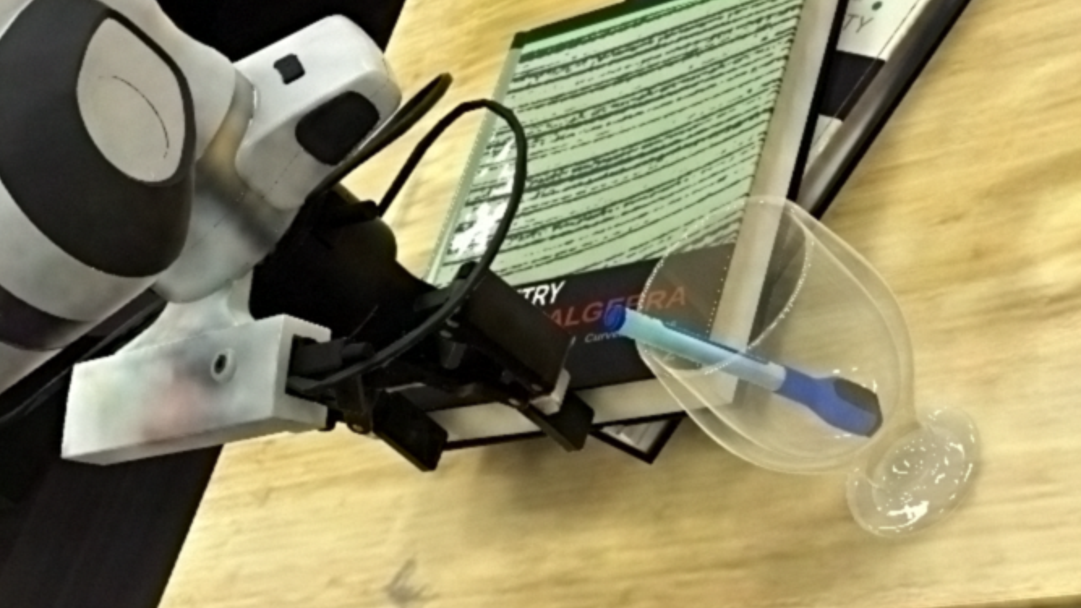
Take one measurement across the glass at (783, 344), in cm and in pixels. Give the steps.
Real size: about 15.0 cm
Edges: (678, 238), (951, 512)
Apparent size = sqrt((951 - 678)^2 + (512 - 238)^2) = 387 px
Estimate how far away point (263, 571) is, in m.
1.036
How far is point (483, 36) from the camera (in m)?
1.210
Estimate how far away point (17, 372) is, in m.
0.677
